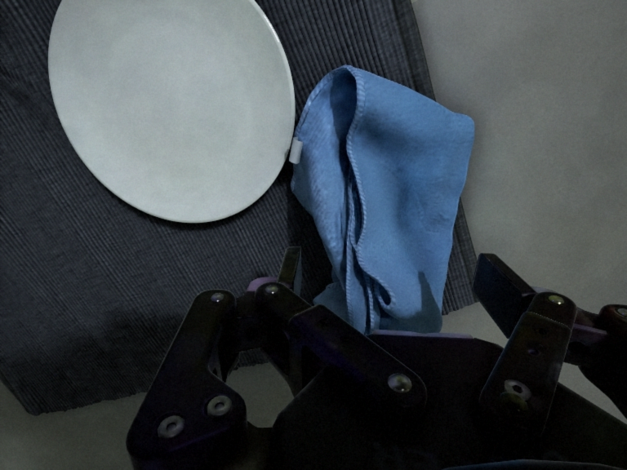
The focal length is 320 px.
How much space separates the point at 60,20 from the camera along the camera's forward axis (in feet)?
0.540

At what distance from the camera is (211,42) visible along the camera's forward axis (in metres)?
0.168

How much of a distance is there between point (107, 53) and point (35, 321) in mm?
227

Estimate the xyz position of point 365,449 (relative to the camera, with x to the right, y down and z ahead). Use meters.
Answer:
(0.010, 0.043, 0.064)

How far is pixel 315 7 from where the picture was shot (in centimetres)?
16.5

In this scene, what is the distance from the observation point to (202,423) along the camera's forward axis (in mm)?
66

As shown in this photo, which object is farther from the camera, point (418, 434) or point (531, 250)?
point (531, 250)

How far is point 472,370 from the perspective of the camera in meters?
0.083

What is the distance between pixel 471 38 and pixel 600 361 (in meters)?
0.159

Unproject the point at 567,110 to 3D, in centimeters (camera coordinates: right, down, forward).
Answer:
(14.2, -7.0, 17.7)

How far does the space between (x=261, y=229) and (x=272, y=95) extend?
8.6 cm

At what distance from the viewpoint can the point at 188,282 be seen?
23.7cm

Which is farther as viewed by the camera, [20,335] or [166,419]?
[20,335]

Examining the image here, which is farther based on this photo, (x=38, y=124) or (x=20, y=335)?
(x=20, y=335)

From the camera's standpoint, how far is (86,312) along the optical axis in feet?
0.837

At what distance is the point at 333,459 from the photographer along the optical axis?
62 mm

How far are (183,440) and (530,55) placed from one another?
0.223 m
